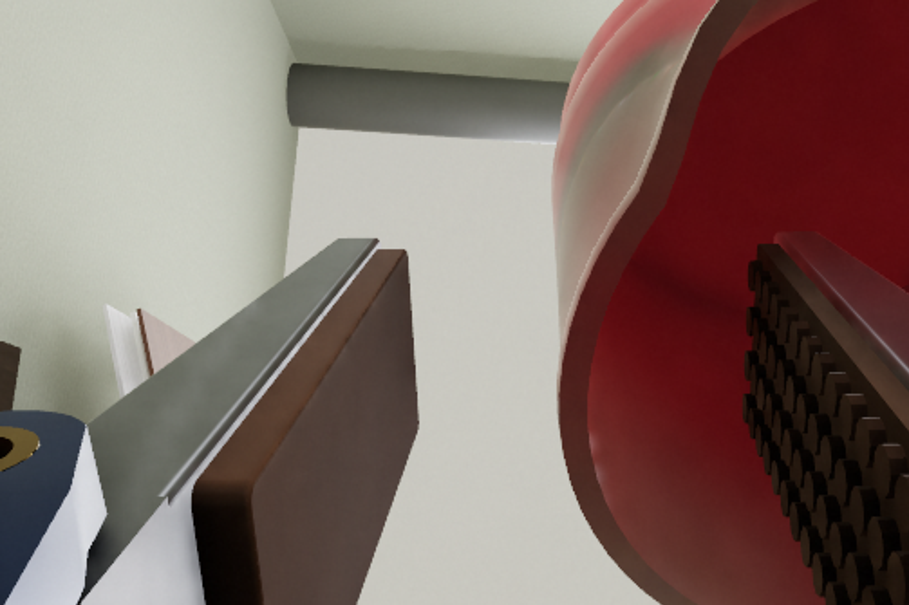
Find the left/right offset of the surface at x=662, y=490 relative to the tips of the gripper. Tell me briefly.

0.012m to the right or so.

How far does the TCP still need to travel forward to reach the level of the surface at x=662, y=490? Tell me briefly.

0.025m forward.

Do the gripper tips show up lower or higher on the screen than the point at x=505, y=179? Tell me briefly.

The gripper tips are lower in the photo.

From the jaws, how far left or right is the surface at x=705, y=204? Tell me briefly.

About 0.023m to the right, I think.

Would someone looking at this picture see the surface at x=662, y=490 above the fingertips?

No.

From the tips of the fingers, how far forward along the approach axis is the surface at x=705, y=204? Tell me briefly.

Approx. 0.074m.

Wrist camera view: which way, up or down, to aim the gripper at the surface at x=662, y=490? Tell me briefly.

Down, in its own frame.

